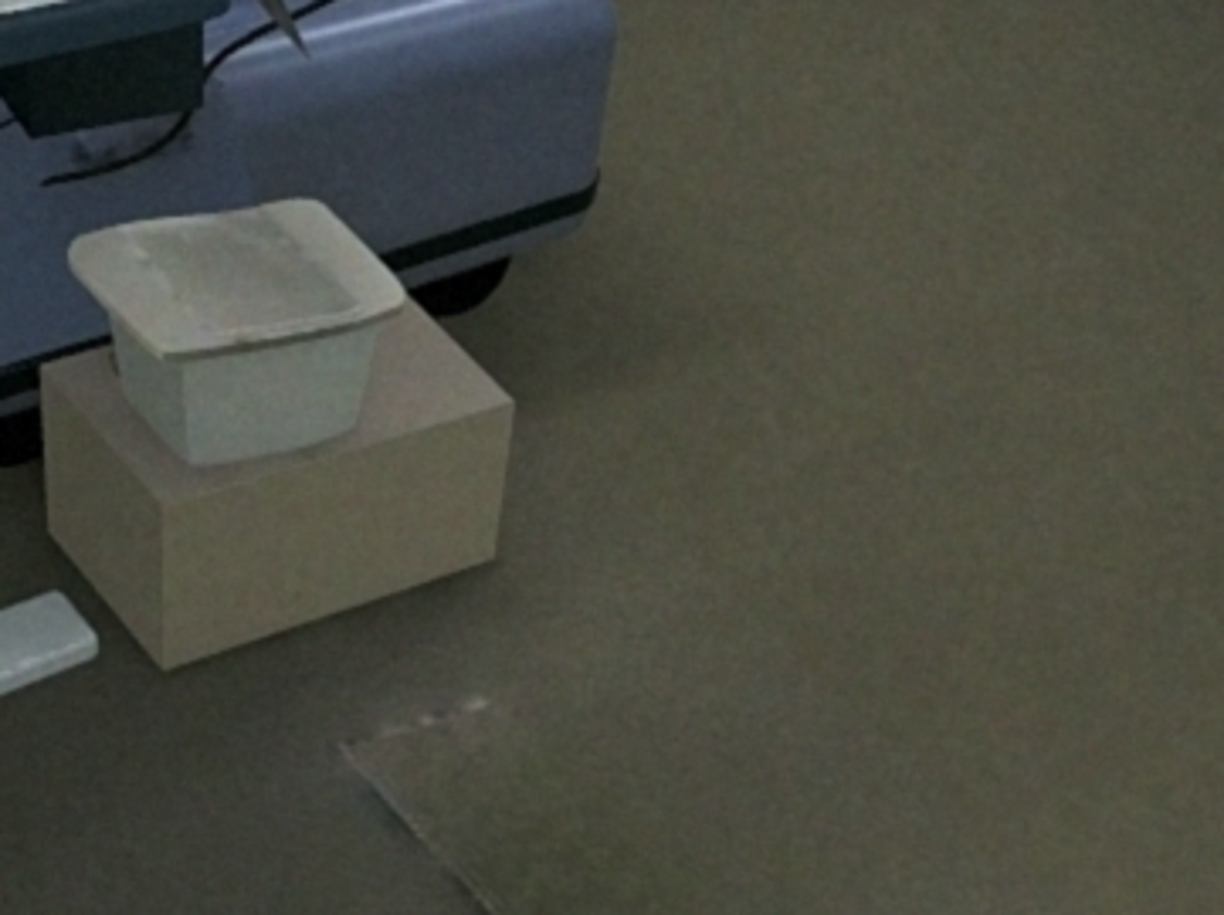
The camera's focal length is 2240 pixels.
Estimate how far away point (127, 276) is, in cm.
172.1
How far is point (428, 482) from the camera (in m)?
1.93
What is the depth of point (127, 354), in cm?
176.8
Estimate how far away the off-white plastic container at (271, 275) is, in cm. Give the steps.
Physical span ≈ 22.2 cm
Edges: (98, 300), (379, 260)
Apparent span = √((379 - 98)² + (300 - 260)²) = 284 px
Distance from the camera = focal length × physical span / apparent span = 2240 × 22.2 / 284 = 175.1 cm
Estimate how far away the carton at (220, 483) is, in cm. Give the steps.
Physical span ≈ 41.7 cm
Edges: (51, 532), (514, 399)
Apparent span = √((514 - 51)² + (532 - 399)²) = 482 px
Distance from the camera = focal length × physical span / apparent span = 2240 × 41.7 / 482 = 193.8 cm
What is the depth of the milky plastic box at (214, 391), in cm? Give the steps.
Physical span ≈ 19.0 cm
Edges: (122, 388), (362, 397)
Apparent span = √((362 - 122)² + (397 - 388)²) = 240 px
Distance from the camera = focal length × physical span / apparent span = 2240 × 19.0 / 240 = 177.3 cm
